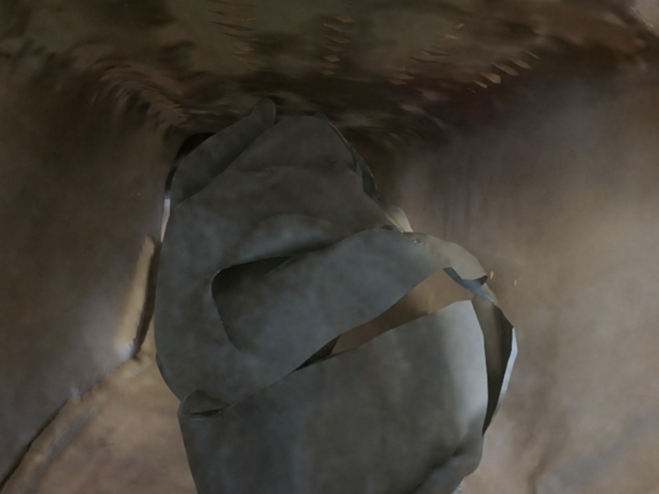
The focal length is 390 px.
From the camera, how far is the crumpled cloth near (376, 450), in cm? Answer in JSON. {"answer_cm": 7.9}
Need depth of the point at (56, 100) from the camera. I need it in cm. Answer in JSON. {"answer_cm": 17.9}
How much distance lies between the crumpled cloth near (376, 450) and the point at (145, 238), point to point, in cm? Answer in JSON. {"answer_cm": 35.1}
